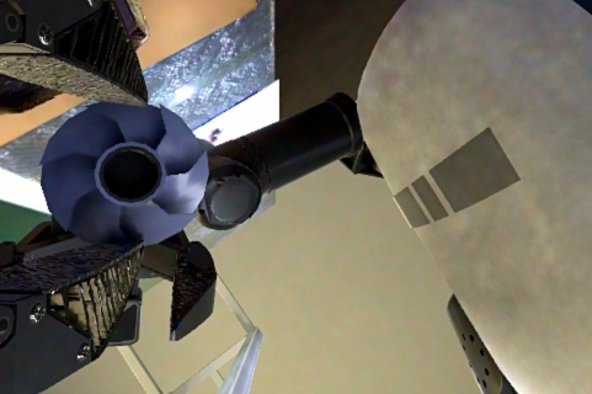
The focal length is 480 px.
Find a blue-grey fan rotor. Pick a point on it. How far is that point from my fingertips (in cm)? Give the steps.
Where the fingertips would meet: pixel (138, 173), depth: about 19.1 cm
Blue-grey fan rotor: pixel (121, 181), depth: about 18.3 cm
Ahead = object depth - fingertip depth = 18.3 - 19.1 = -0.8 cm
Right of the fingertips: about -0.3 cm
Down from the fingertips: about 0.3 cm
Distance = sqrt(ahead^2 + right^2 + down^2) = sqrt((-0.8)^2 + (-0.3)^2 + 0.3^2) = 0.9 cm
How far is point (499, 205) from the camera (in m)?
0.203
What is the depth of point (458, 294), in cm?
29.5
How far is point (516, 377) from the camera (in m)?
0.276
